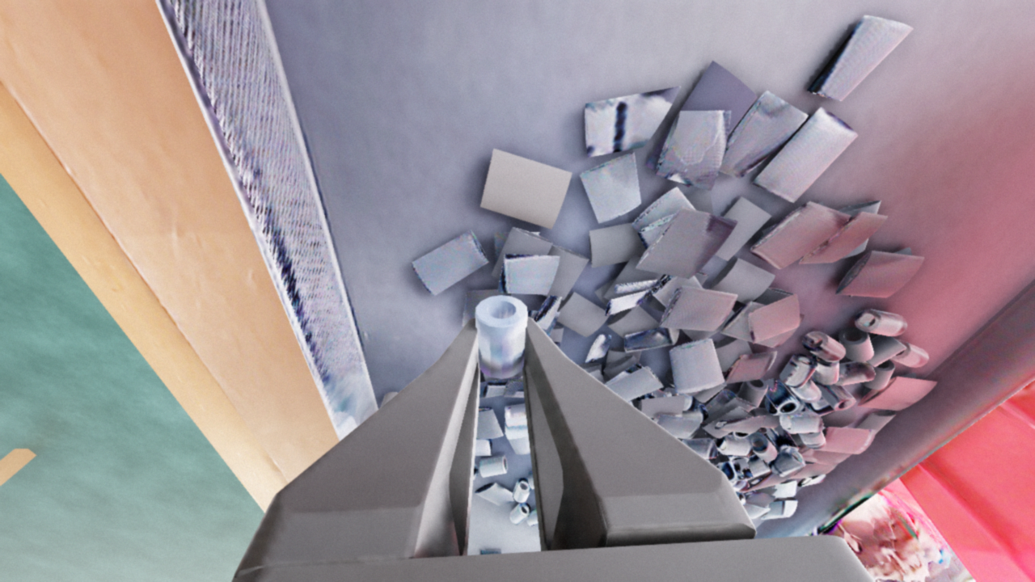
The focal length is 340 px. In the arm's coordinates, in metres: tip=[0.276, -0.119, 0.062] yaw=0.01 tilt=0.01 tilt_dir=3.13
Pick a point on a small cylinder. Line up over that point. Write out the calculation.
Small cylinder: pixel (802, 365)
Where the gripper would land: (500, 265)
Gap right in the picture ≈ 0.179 m
Gap up in the picture ≈ -0.066 m
Picture right, in the arm's axes = (cos(yaw), sin(yaw)) = (cos(0.01), sin(0.01)) = (1.000, 0.010)
Picture up, in the arm's axes = (-sin(yaw), cos(yaw)) = (-0.010, 1.000)
Move = gap right * picture right + gap up * picture up = 0.179 * (1.000, 0.010) + (-0.066) * (-0.010, 1.000) = (0.180, -0.064) m
Target = tip + move = (0.276, -0.119) + (0.180, -0.064) = (0.456, -0.183) m
Length of the move = sqrt(0.180^2 + (-0.064)^2) = 0.191 m
Lined up to begin with (within 0.02 m)? 0.191 >= 0.02, so no
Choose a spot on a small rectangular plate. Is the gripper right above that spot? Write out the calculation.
Small rectangular plate: pixel (635, 341)
Where the gripper would land: (500, 265)
Gap right in the picture ≈ 0.075 m
Gap up in the picture ≈ -0.047 m
Picture right, in the arm's axes = (cos(yaw), sin(yaw)) = (cos(0.01), sin(0.01)) = (1.000, 0.010)
Picture up, in the arm's axes = (-sin(yaw), cos(yaw)) = (-0.010, 1.000)
Move = gap right * picture right + gap up * picture up = 0.075 * (1.000, 0.010) + (-0.047) * (-0.010, 1.000) = (0.075, -0.046) m
Target = tip + move = (0.276, -0.119) + (0.075, -0.046) = (0.351, -0.165) m
Length of the move = sqrt(0.075^2 + (-0.046)^2) = 0.088 m
Lined up (within 0.02 m)? 0.088 >= 0.02, so no
